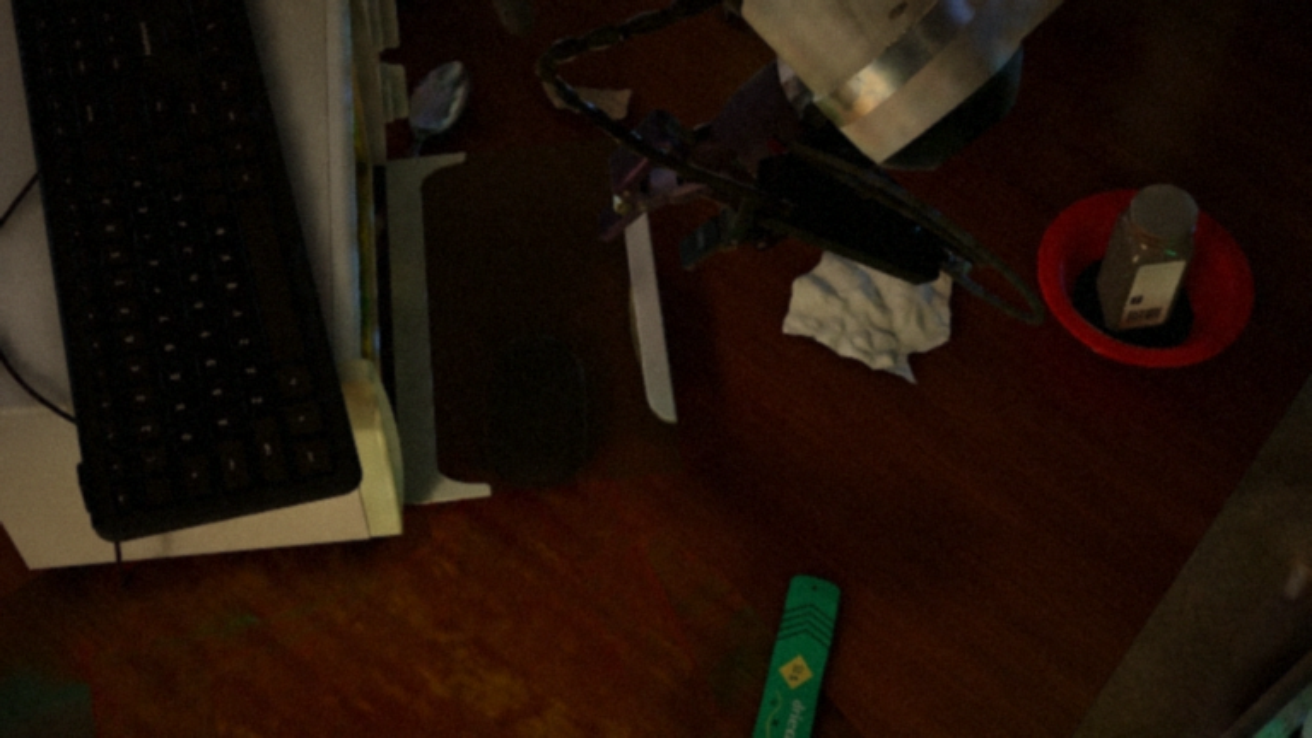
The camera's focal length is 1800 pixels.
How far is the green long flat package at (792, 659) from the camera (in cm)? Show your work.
True span ≈ 3.3 cm
Endpoints: (772, 654), (824, 667)
Span in the image = √((824 − 772)² + (667 − 654)²) = 54 px
Distance = focal length × true span ÷ span in the image = 1800 × 3.3 ÷ 54 = 110.0 cm
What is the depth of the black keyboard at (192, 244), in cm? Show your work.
True span ≈ 13.7 cm
Endpoints: (53, 274), (300, 222)
Span in the image = √((300 − 53)² + (274 − 222)²) = 252 px
Distance = focal length × true span ÷ span in the image = 1800 × 13.7 ÷ 252 = 97.9 cm
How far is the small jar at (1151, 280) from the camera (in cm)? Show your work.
True span ≈ 5.6 cm
Endpoints: (1102, 261), (1180, 291)
Span in the image = √((1180 − 1102)² + (291 − 261)²) = 84 px
Distance = focal length × true span ÷ span in the image = 1800 × 5.6 ÷ 84 = 120.0 cm
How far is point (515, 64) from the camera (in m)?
1.376
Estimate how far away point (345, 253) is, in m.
1.026
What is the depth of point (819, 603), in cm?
113.0
